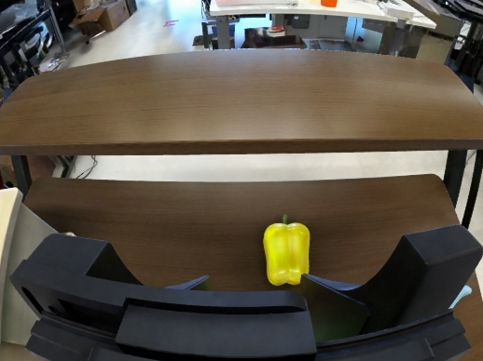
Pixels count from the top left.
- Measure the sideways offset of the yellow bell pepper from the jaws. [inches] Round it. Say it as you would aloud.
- One inch right
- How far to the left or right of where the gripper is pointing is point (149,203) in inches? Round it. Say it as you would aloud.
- Five inches left
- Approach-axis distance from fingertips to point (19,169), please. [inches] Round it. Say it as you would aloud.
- Six inches
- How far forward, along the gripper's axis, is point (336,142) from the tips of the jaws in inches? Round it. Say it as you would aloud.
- Three inches
